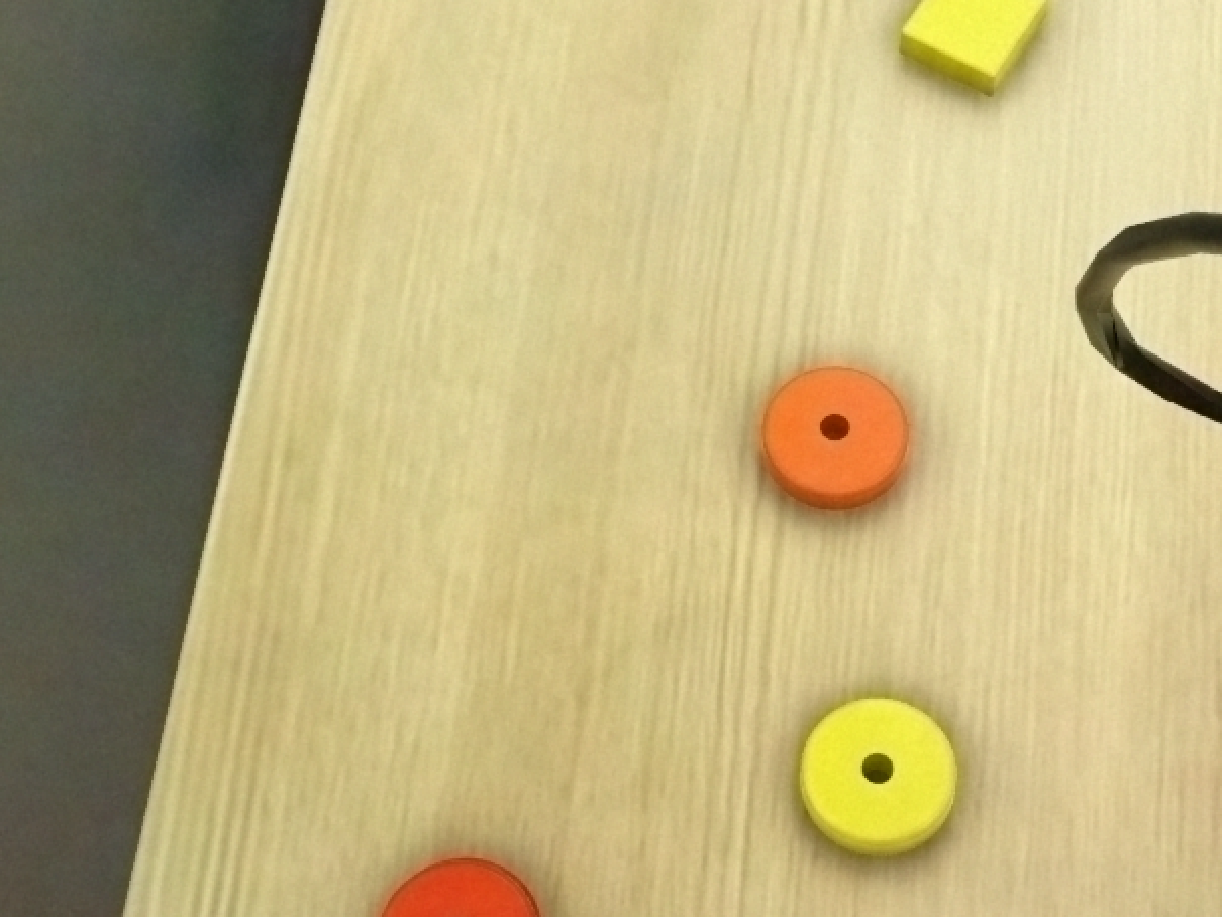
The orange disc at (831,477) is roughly 0.036 m across.
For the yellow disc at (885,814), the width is 0.037 m.
